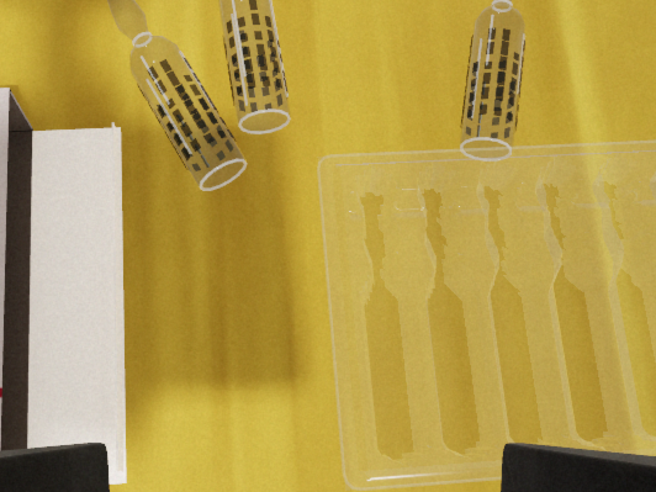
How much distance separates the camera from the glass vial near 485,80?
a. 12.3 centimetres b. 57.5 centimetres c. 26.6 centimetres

c.

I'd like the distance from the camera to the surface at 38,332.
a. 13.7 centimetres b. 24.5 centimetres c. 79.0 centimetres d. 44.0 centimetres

b.

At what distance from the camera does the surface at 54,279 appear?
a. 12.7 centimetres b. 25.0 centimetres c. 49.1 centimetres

b.

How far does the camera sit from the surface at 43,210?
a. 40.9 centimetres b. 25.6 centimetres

b.

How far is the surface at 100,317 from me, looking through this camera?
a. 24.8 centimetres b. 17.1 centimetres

a.

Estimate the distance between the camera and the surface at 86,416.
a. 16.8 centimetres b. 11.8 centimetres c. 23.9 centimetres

c.

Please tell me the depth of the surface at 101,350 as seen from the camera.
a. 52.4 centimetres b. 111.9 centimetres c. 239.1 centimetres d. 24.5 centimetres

d.

